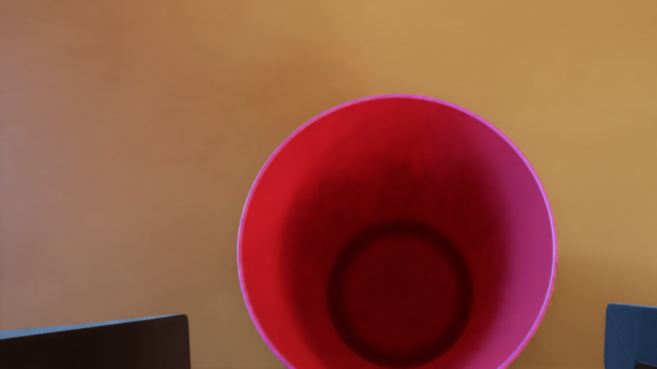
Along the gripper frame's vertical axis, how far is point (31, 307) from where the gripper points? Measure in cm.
3.2 cm down.
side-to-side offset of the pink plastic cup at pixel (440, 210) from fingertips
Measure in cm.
1.6 cm right.
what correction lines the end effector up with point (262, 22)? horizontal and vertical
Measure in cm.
6.5 cm left / 8.1 cm up.
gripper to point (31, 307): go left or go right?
Left.
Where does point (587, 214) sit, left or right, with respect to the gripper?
Right.
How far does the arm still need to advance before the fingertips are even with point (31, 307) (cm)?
8.9 cm.
